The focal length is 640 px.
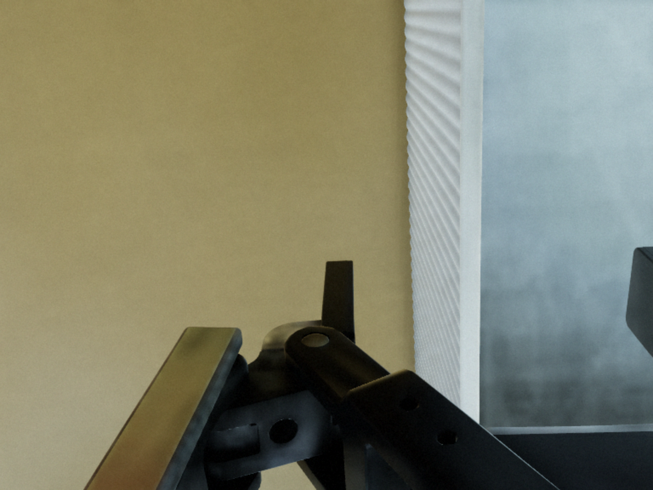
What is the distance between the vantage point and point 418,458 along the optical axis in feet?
0.26

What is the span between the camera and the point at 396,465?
0.278ft

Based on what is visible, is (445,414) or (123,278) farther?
(123,278)

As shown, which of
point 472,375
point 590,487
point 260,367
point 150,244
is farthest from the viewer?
point 150,244

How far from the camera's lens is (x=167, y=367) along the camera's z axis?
0.10 m

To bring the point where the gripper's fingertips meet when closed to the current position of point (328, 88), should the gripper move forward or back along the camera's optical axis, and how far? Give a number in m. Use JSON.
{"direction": "forward", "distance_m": 0.142}

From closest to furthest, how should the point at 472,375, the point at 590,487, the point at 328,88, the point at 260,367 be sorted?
1. the point at 590,487
2. the point at 260,367
3. the point at 472,375
4. the point at 328,88

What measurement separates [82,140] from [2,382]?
0.15 meters

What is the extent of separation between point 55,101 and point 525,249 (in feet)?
0.81

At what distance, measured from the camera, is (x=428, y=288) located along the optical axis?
0.28 m

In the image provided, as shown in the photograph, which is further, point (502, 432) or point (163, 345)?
point (163, 345)

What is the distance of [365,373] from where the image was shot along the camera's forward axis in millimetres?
106

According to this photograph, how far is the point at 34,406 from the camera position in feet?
1.20

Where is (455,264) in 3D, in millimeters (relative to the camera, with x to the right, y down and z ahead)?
(41, 6, 204)

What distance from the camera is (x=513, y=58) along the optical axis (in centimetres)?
30.4

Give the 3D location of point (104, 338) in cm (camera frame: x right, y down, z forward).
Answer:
(-12.2, 5.1, 35.2)

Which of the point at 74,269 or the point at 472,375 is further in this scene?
the point at 74,269

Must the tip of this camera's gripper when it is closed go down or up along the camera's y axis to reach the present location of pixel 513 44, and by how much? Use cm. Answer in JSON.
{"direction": "up", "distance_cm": 10.3}

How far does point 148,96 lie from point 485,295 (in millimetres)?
201

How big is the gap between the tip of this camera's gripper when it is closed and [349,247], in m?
0.17

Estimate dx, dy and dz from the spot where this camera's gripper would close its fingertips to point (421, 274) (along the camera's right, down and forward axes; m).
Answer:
(0.002, 0.005, 0.129)

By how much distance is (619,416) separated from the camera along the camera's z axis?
0.38 metres

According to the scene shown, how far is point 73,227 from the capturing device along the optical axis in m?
0.33

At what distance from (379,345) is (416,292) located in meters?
0.04

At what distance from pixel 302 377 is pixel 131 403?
0.29 m

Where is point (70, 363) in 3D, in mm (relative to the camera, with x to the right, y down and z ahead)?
(-143, 66, 357)

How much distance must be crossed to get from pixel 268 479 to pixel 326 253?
0.493 feet
